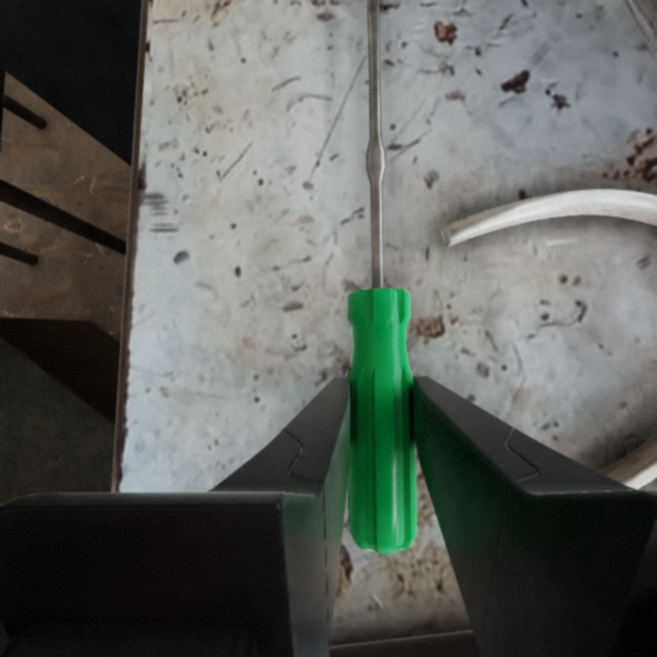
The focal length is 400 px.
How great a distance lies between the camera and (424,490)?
126mm

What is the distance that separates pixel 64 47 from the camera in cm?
38.0

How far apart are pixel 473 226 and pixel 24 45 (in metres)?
0.474

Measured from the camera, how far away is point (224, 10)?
0.130 m

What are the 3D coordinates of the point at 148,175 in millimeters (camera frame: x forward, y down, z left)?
(131, -50, 58)

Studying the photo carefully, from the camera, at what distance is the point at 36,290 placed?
100.3 cm

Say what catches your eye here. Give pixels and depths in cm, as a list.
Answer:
- curved white rod [476, 226]: 11.6 cm
- small green handled screwdriver [372, 509]: 10.0 cm

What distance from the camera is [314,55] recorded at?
12.8 cm

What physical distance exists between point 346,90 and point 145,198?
7.3 centimetres

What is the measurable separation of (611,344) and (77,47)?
49.6 centimetres

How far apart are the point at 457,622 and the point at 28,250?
3.986 feet

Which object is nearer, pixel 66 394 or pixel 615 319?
pixel 615 319

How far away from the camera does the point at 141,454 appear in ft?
0.427

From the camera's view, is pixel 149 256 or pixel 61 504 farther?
pixel 149 256

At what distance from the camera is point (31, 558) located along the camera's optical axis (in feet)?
0.120

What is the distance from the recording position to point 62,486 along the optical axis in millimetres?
749

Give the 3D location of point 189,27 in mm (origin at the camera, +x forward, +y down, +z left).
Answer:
(130, -97, 45)

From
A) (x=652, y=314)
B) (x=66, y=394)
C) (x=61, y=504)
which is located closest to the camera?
(x=61, y=504)
